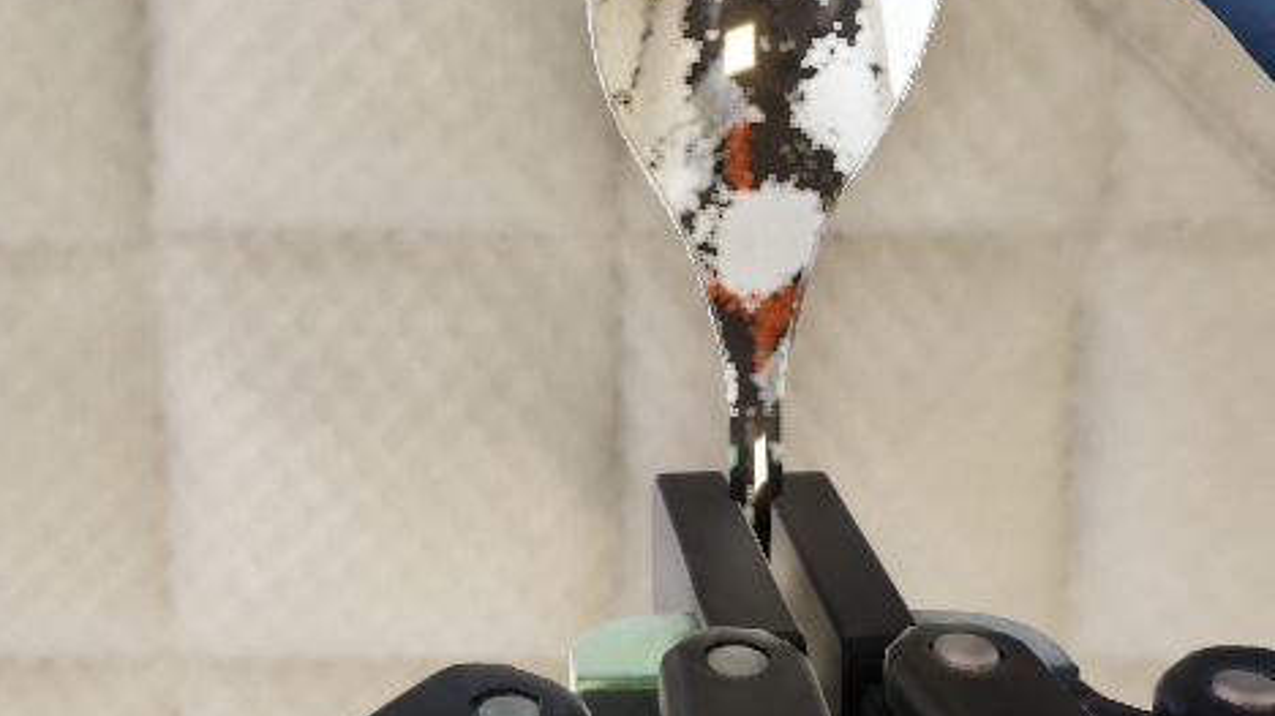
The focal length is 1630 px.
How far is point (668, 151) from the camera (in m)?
0.16
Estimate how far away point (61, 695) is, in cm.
19.8
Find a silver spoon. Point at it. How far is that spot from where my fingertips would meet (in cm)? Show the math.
Where the fingertips would meet: pixel (739, 563), depth ≈ 16.9 cm
Silver spoon: pixel (796, 39), depth ≈ 15.6 cm
Ahead = object depth - fingertip depth = 15.6 - 16.9 = -1.3 cm
Right of the fingertips ≈ 0.3 cm
Down from the fingertips ≈ -5.3 cm
Total distance = √(ahead² + right² + down²) = √((-1.3)² + 0.3² + (-5.3)²) = 5.5 cm
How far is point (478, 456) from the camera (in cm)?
18.7
